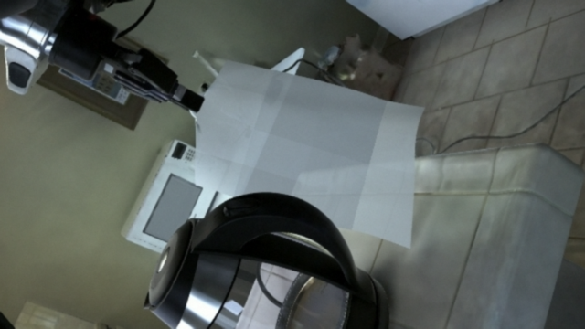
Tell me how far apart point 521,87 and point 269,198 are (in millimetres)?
1791

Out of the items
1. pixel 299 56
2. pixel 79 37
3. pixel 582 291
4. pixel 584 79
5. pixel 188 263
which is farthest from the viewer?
pixel 299 56

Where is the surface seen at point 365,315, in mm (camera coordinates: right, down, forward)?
(77, 161, 520)

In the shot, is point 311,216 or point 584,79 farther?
point 584,79

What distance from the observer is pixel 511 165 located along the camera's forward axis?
1.586ft

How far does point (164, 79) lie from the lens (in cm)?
56.6

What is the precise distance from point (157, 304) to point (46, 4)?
33.7cm

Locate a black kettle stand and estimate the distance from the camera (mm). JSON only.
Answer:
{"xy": [381, 291], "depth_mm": 560}

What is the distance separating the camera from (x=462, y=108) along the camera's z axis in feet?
7.328

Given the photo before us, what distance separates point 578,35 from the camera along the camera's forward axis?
1812 mm

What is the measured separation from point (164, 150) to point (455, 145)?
1.436m

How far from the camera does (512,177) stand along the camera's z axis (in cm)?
47.5

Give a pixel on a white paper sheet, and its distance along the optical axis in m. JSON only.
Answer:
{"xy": [325, 162], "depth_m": 0.613}

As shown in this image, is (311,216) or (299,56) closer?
(311,216)

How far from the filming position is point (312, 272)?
0.499m

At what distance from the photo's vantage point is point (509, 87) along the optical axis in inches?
79.41

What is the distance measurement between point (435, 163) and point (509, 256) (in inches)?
6.98

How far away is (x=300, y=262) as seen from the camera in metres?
0.499

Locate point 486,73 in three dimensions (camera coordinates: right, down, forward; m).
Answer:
(0.873, -0.409, 2.195)
